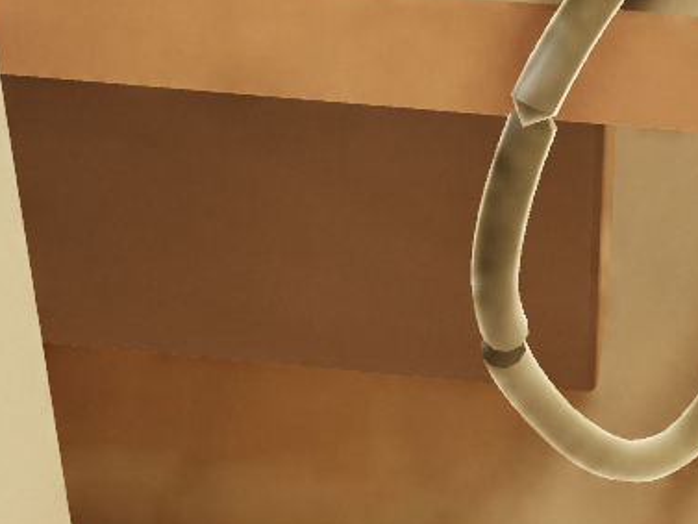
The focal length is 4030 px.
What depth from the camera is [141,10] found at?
44.0 cm

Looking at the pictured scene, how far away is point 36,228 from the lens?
52.8cm

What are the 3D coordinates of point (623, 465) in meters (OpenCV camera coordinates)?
(0.033, 0.025, 0.489)

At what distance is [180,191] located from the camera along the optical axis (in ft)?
1.691

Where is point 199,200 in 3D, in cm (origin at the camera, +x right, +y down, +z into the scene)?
(-1.9, -0.8, 51.7)

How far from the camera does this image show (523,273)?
52.3 cm

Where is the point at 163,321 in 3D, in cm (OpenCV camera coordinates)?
(-2.5, 0.8, 54.6)

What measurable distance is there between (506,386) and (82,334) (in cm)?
11.0

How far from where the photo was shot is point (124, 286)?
1.768ft

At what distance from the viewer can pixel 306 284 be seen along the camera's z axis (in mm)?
532

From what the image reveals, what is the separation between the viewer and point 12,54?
1.481 feet

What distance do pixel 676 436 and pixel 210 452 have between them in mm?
72

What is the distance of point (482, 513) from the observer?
542 mm

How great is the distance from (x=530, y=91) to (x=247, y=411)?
14.1cm

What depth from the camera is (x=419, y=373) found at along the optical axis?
21.65 inches

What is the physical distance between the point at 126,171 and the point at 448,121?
0.045 m

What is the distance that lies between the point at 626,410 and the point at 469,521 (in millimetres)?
27
